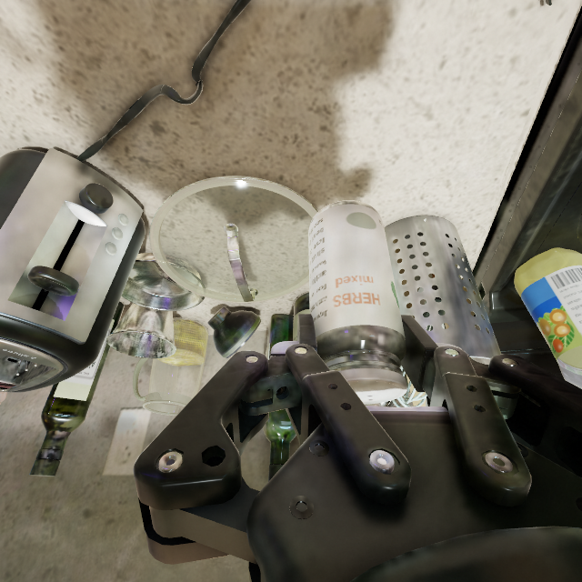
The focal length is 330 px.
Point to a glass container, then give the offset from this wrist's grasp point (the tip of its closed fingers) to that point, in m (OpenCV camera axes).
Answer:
[185,376], offset (-0.220, 0.130, 0.403)

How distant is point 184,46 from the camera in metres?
0.25

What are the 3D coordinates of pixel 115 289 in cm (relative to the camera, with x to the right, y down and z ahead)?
(-18.0, -0.1, 33.6)

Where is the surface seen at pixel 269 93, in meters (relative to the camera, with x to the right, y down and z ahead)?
(-0.019, -0.171, 0.282)

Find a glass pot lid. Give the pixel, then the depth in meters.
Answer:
[236,225], 0.373 meters

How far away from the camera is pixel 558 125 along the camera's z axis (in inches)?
10.62

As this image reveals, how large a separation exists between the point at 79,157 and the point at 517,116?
42.3 centimetres

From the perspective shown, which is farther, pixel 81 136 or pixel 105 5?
pixel 81 136

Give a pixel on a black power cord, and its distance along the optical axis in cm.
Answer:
(140,106), 28.3 cm

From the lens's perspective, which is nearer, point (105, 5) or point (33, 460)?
point (105, 5)

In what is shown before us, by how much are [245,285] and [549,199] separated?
32.4 centimetres

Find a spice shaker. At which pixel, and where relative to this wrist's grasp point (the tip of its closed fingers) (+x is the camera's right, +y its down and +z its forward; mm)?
(360, 308), offset (-1, -12, -27)

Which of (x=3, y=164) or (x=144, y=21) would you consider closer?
(x=144, y=21)

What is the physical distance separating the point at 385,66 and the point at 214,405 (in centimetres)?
29.1

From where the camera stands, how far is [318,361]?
117 mm

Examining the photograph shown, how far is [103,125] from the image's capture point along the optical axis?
309 mm

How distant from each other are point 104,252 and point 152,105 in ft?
0.48

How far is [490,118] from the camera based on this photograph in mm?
298

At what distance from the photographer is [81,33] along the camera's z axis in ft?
0.81

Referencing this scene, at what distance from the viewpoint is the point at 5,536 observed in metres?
0.56

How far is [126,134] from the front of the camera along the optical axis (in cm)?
31.6
